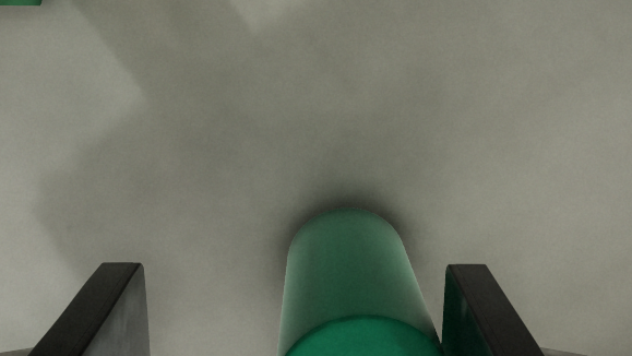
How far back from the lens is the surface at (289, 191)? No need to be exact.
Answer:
16 centimetres
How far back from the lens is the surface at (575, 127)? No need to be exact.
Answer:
16 centimetres
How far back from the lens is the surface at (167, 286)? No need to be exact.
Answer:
17 centimetres
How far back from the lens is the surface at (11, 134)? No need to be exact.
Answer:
16 centimetres
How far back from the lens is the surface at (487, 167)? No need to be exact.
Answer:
16 centimetres
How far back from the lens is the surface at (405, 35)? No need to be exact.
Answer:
15 centimetres
